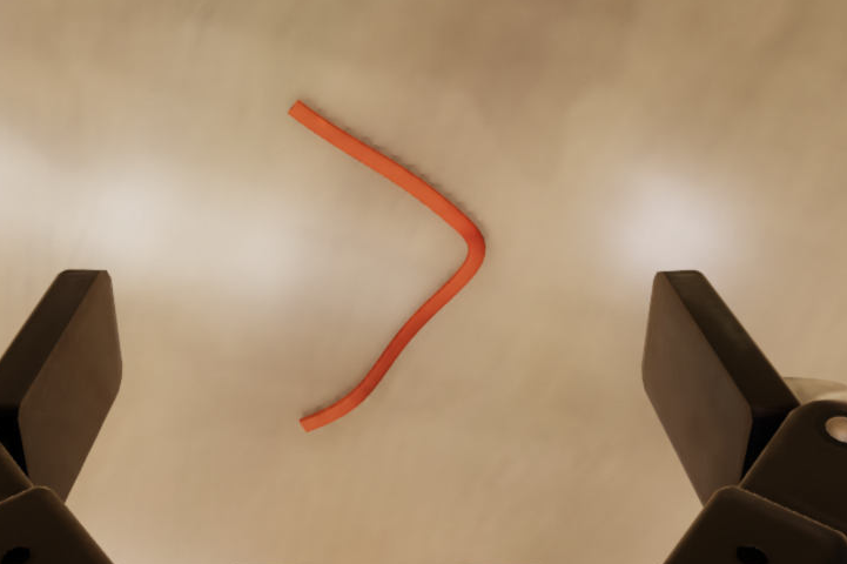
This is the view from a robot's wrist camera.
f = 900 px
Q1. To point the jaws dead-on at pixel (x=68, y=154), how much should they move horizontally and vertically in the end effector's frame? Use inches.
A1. left: 2.4 in; up: 0.5 in

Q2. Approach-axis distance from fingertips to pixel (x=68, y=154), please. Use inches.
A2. 1.1 in

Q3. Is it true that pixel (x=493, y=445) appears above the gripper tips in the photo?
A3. no

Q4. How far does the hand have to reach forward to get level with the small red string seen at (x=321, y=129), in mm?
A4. 24 mm

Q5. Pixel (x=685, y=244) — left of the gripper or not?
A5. no

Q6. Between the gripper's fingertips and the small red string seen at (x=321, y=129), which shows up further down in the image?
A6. the gripper's fingertips

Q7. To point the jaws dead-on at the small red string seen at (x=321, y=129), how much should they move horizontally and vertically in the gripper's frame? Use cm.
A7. left: 1.1 cm; up: 1.8 cm

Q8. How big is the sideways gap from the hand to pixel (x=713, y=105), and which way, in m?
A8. right: 0.063 m

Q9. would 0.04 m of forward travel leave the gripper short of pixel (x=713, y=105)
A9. no

